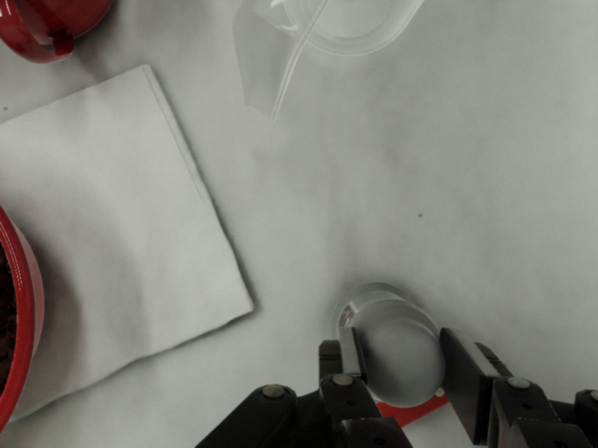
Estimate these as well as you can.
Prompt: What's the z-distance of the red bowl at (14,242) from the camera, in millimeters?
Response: 181 millimeters

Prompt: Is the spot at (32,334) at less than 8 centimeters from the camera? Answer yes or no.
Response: no

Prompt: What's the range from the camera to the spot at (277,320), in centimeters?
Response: 23.7 centimeters

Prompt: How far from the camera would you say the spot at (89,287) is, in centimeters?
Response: 23.6 centimeters

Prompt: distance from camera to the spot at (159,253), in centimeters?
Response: 23.5 centimeters

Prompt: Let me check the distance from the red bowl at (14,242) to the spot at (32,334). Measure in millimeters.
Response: 38 millimeters

